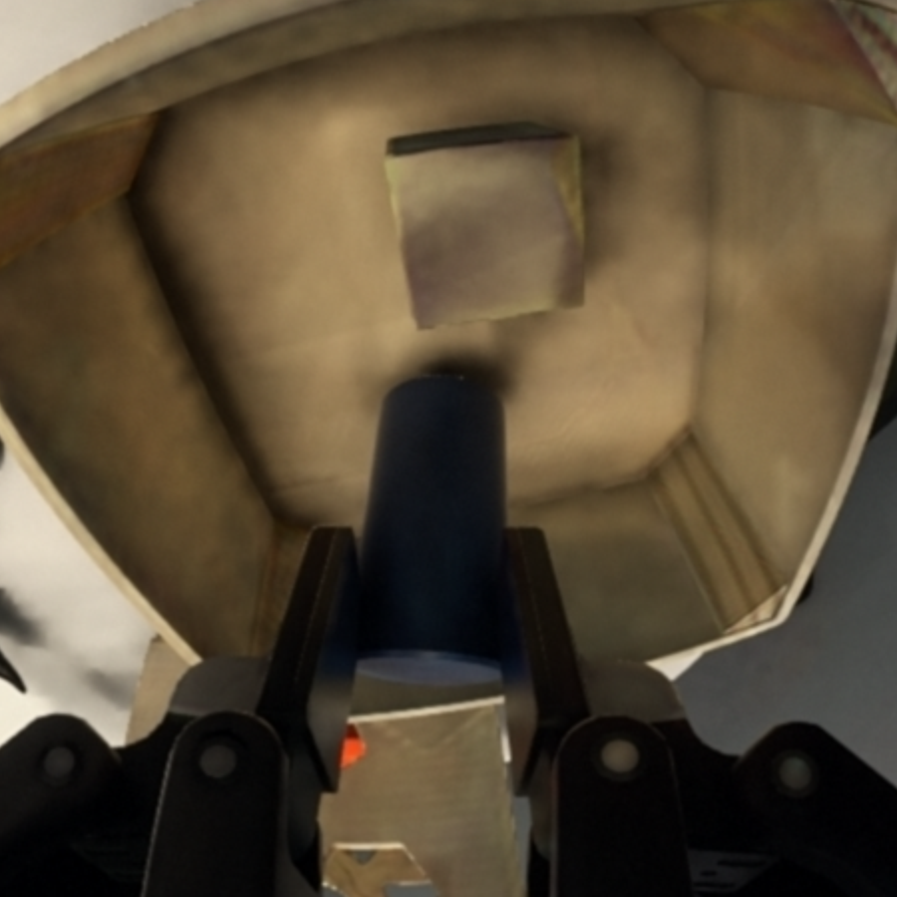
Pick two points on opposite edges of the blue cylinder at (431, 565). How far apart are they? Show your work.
Real size ≈ 6.0 cm
Edge pixels: (427, 683), (439, 374)
Size in the image = √((439 - 427)² + (683 - 374)²) = 309 px
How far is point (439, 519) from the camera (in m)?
0.091
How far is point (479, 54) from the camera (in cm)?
8.3
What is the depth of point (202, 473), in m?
0.111
